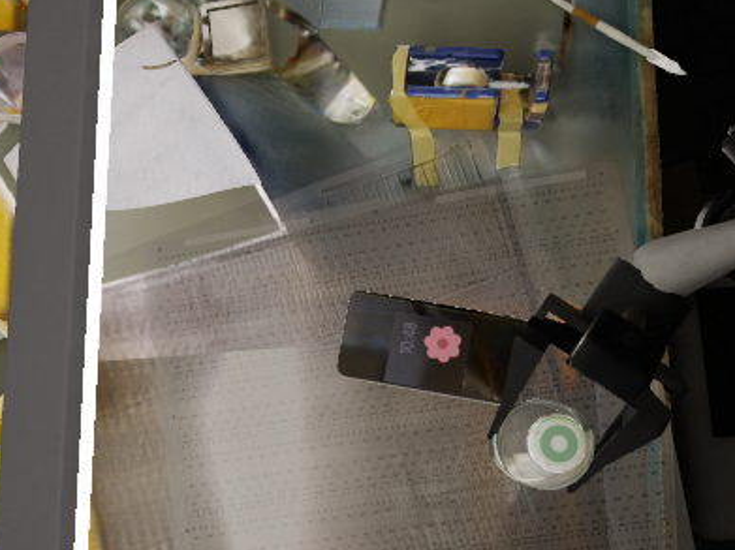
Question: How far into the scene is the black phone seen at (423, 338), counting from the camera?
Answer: Around 80.9 cm

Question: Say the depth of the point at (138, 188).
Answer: Around 86.7 cm

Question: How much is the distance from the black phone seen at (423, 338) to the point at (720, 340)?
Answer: Around 63.7 cm

